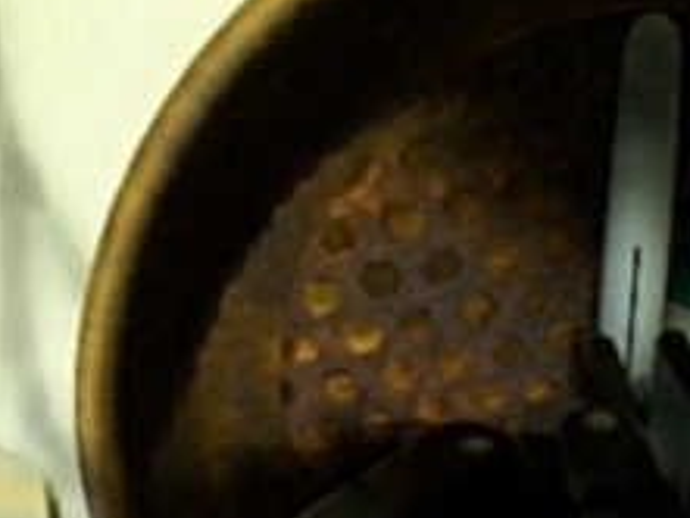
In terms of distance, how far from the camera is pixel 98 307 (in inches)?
6.59

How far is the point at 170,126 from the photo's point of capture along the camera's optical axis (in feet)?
0.504

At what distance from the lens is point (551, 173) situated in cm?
20.4

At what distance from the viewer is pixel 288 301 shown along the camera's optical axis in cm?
21.9

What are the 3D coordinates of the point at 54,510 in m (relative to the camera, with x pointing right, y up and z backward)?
(-0.077, -0.070, -0.256)

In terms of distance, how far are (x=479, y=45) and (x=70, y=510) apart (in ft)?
0.555

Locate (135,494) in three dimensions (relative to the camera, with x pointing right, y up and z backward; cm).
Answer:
(-4.2, -5.0, -19.4)

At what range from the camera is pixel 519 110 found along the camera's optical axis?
0.199 m

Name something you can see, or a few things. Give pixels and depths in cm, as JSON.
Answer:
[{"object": "slim marker", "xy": [647, 238], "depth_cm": 14.5}]

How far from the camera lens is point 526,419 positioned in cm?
13.3

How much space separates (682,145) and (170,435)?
138 mm

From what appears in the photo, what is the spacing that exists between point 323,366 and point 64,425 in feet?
0.239

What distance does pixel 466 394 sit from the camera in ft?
0.743

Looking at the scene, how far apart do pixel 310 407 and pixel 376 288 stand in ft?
0.120

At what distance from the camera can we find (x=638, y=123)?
140 millimetres
